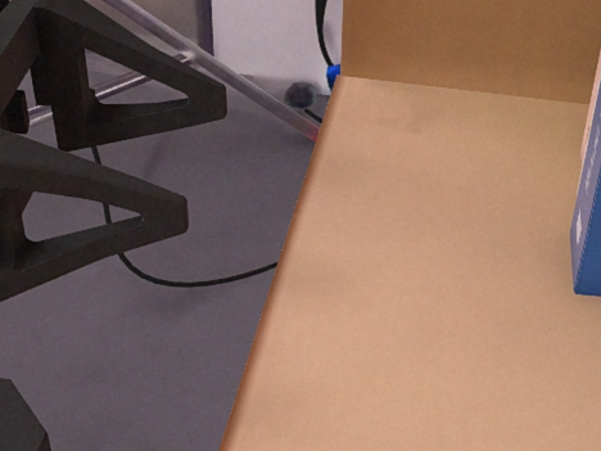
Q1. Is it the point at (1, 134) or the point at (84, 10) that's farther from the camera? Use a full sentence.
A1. Checking the point at (1, 134) against the point at (84, 10), the farther from the camera turns out to be the point at (84, 10).

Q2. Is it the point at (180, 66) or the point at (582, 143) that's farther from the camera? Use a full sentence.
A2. Checking the point at (180, 66) against the point at (582, 143), the farther from the camera turns out to be the point at (582, 143).

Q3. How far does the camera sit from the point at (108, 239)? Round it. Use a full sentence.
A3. The point at (108, 239) has a depth from the camera of 41 cm.

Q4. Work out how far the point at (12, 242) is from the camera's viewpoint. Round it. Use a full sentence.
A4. The camera's distance to the point at (12, 242) comes out to 41 cm.

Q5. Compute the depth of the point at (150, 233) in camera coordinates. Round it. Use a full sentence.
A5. The camera depth at the point at (150, 233) is 41 cm.

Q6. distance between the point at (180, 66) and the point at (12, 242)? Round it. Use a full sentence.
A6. The real-world distance between the point at (180, 66) and the point at (12, 242) is approximately 10 cm.

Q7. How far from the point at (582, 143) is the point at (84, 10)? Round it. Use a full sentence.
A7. The point at (84, 10) and the point at (582, 143) are 25 cm apart.

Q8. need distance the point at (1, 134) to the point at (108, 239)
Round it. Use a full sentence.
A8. In the real scene, the point at (1, 134) and the point at (108, 239) are separated by 5 cm, point to point.

